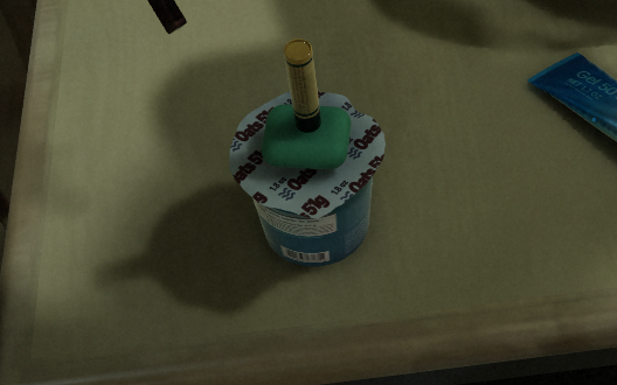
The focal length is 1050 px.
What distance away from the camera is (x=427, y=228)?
0.718 m

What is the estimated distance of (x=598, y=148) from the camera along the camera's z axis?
0.747 meters

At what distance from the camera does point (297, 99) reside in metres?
0.612

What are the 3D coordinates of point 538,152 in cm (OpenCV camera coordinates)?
(16.6, -2.9, 75.0)

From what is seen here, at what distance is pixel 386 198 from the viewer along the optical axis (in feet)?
2.412

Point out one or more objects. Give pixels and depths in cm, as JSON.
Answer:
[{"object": "small yellow tube", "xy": [302, 102], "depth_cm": 61.3}, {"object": "blue tube", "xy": [573, 83], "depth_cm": 77.0}, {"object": "green rounded block", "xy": [292, 152], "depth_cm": 63.4}]

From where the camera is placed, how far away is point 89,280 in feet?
2.343

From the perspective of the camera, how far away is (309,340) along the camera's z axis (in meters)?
0.673

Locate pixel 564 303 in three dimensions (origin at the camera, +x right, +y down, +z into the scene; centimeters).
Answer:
(16.6, 7.2, 67.3)

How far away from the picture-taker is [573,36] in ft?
2.682

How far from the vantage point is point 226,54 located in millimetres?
834
